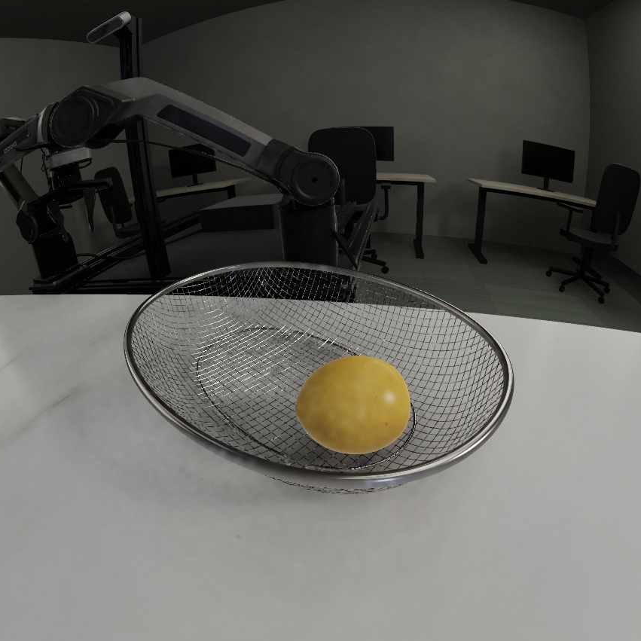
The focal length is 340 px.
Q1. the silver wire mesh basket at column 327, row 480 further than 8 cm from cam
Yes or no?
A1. Yes

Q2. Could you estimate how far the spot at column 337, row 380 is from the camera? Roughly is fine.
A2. 17 cm

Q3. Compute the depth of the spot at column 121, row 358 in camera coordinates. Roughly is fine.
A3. 32 cm

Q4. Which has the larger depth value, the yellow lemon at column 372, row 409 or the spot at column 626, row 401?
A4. The spot at column 626, row 401

